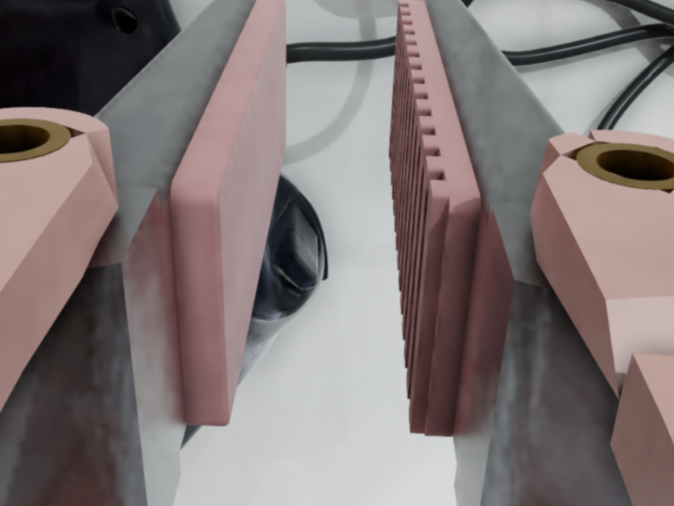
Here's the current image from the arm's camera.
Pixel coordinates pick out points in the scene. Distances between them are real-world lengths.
distance from point (x=254, y=200) to point (x=197, y=91) = 0.5in
point-to-point distance point (x=349, y=458)–point (x=277, y=19) = 6.8in
nearer of point (x=277, y=19) and point (x=197, y=91) = point (x=197, y=91)
measured depth of point (x=200, y=69) = 2.8in
point (x=526, y=414) depth estimate = 1.8in
point (x=349, y=458) camera depth = 9.6in
point (x=222, y=493) ↔ point (x=200, y=69) distance = 7.3in
sensor-to-point (x=254, y=200) distance = 3.0in
